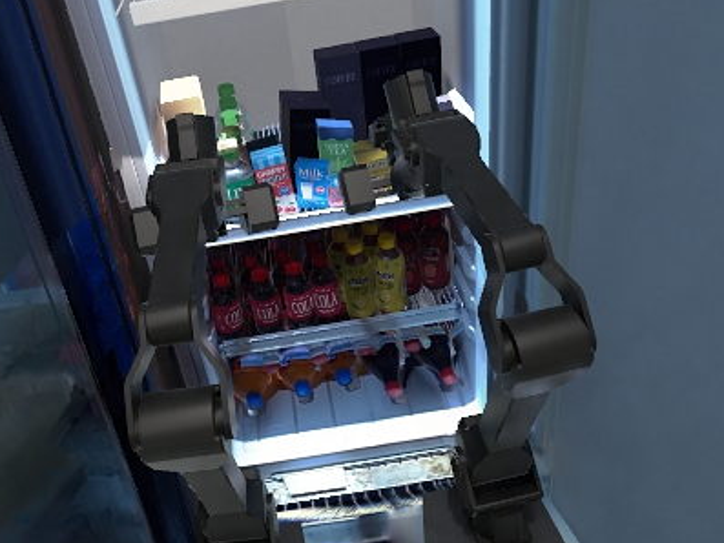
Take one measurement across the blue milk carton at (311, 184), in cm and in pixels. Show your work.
True size ≈ 7.7 cm
Edges: (311, 158), (311, 207)
Size in the image = 207 − 158 = 49 px
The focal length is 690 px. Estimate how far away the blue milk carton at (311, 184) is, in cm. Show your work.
Depth = focal length × true size / size in the image = 690 × 7.7 / 49 = 108.4 cm
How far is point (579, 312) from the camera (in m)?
0.590
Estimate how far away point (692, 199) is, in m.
0.628
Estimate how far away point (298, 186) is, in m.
1.040
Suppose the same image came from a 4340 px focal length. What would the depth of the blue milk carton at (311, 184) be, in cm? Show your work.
Depth = focal length × true size / size in the image = 4340 × 7.7 / 49 = 682.0 cm
